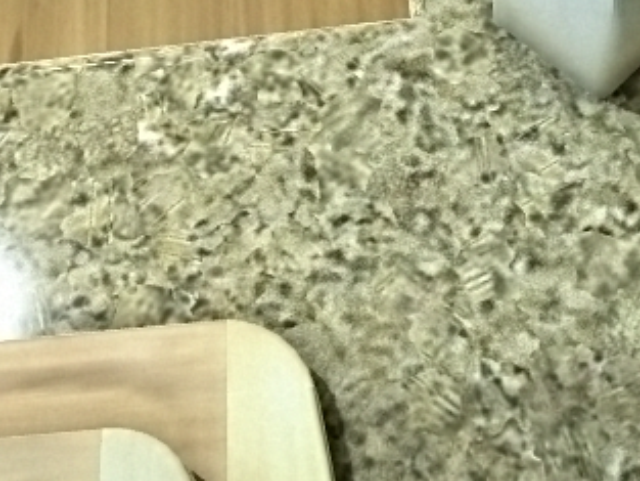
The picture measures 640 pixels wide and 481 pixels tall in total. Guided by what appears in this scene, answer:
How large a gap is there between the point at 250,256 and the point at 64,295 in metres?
0.071

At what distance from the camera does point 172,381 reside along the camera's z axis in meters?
0.446

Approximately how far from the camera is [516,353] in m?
0.451

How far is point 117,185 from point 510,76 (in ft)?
0.529

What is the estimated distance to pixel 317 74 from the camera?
0.511 metres

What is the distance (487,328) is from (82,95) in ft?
0.632

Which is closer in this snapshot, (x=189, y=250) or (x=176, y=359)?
(x=176, y=359)

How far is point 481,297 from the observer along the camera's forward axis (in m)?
0.462

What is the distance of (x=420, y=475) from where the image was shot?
17.22 inches

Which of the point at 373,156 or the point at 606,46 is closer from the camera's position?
the point at 606,46

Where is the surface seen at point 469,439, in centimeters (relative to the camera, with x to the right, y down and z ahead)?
(5.2, 6.9, 44.0)

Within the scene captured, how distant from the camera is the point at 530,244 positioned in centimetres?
46.8

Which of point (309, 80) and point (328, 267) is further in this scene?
point (309, 80)

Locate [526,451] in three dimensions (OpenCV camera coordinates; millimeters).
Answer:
(72, 73, 436)

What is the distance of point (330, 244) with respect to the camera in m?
0.478

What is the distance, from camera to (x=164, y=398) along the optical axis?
0.444 m

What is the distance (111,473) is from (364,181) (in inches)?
5.77

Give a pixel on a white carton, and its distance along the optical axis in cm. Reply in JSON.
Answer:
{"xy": [593, 1], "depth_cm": 44.4}
